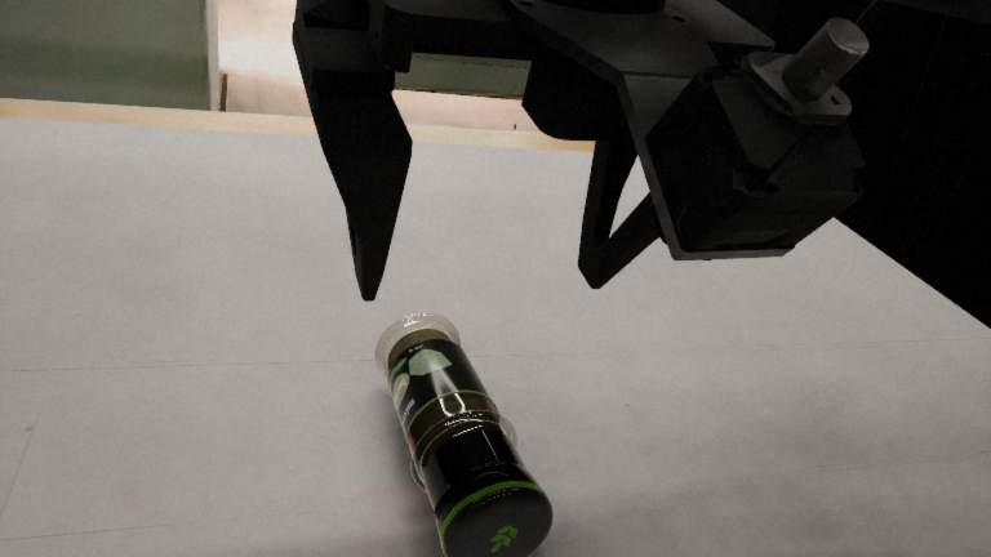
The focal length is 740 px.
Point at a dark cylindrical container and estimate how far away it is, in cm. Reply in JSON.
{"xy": [412, 353], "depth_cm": 30.9}
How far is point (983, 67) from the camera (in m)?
1.315
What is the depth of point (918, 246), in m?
1.448
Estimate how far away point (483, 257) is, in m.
0.468
